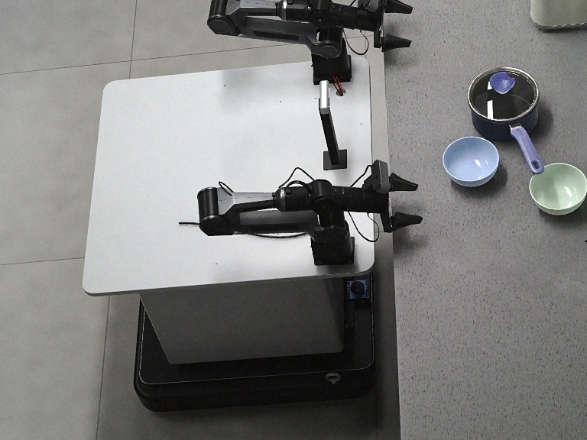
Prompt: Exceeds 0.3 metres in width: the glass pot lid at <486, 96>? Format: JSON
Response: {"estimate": false}

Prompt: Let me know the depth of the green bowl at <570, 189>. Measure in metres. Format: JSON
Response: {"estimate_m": 3.48}

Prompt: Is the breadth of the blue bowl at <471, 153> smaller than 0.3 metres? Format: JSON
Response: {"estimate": true}

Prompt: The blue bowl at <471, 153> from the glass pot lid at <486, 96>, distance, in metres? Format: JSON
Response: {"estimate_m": 0.14}

